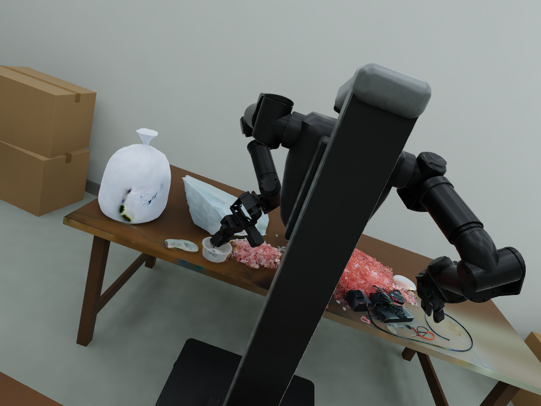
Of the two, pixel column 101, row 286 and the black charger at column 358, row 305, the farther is pixel column 101, row 286.
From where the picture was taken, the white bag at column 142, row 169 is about 4.4 feet away.
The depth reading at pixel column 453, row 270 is 3.1 feet.
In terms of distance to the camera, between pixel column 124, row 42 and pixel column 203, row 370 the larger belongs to pixel column 124, row 42.
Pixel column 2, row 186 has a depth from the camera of 7.9 feet.
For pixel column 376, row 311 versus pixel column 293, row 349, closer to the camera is pixel column 293, row 349.
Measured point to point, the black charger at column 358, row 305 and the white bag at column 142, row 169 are 3.2 feet apart.
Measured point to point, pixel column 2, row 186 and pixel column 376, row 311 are 8.3 feet apart.
